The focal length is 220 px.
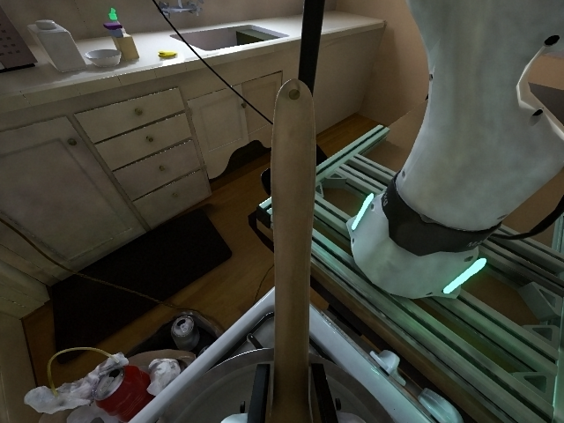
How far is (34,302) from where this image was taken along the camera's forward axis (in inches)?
43.80

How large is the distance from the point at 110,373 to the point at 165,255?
1028 millimetres

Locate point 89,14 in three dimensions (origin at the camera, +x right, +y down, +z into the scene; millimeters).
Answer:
(-1039, -1063, 1195)

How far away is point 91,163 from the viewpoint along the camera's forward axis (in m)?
1.02

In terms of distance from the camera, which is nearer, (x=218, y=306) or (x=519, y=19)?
(x=519, y=19)

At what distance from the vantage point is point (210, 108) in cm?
132.7

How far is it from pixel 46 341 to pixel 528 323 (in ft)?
5.59

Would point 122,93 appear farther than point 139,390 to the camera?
Yes

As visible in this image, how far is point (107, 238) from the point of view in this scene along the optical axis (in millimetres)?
1295

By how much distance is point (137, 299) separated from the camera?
1.19m

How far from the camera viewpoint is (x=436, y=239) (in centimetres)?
23.7

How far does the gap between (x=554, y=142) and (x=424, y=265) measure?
0.16 meters

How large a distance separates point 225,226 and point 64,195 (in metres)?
0.82

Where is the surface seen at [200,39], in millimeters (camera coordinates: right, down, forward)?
(-563, -1190, 1529)

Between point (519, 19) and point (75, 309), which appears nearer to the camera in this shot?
point (519, 19)

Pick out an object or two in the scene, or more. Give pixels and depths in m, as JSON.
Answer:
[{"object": "sink door", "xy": [225, 114], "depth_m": 1.424}, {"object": "wooden spoon", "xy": [294, 313], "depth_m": 0.116}, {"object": "tan block", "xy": [123, 41], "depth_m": 0.990}, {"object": "drawer", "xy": [109, 117], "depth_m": 0.982}]

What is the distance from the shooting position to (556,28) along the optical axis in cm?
13.0

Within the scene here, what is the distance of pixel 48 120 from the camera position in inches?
33.35
